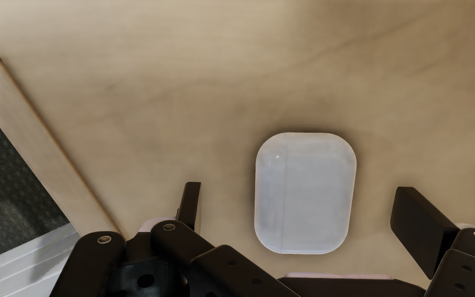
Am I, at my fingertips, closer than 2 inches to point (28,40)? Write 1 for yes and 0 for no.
0
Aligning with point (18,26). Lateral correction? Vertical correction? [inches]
left 4.8 inches, up 3.0 inches
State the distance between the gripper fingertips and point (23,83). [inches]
around 5.3 inches
